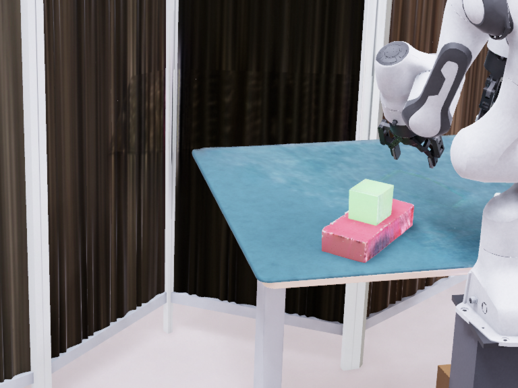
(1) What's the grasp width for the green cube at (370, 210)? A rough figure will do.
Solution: 10 cm
